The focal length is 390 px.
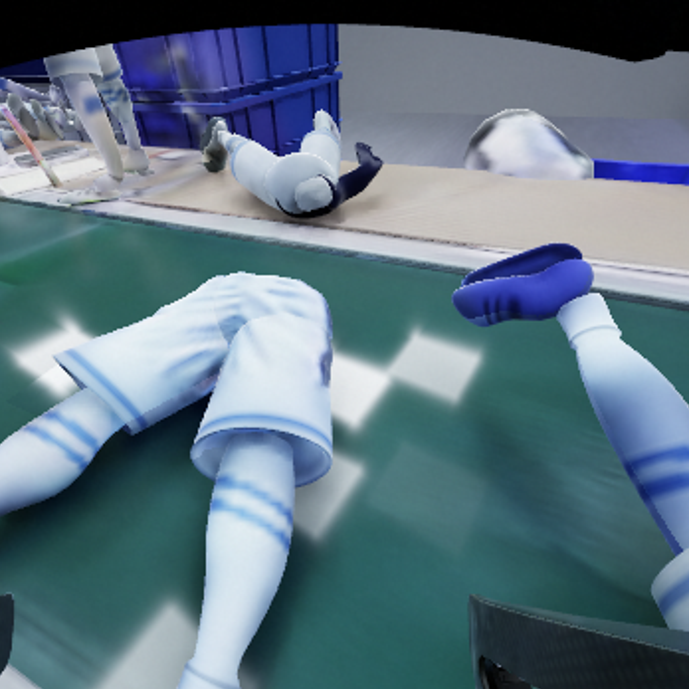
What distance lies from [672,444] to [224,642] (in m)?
0.19

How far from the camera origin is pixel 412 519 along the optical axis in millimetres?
207

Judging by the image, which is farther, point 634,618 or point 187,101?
point 187,101

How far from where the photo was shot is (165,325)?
0.24m

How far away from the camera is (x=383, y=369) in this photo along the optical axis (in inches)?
11.89

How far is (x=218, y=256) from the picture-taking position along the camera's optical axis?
1.512ft

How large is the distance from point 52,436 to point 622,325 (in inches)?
16.74

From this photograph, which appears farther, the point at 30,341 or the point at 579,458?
the point at 30,341

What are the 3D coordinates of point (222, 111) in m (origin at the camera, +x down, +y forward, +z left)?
(-0.488, 0.829, 0.262)

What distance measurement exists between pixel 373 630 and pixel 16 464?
19.7 centimetres

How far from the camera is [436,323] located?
0.35m

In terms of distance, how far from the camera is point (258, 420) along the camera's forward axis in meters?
0.18

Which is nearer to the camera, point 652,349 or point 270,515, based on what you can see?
point 270,515

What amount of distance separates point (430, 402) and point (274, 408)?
13.0 centimetres

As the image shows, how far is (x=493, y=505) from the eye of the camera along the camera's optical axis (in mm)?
214

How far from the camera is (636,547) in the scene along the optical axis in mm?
197

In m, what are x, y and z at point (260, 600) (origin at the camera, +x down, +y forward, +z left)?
(0.107, 0.154, 0.036)

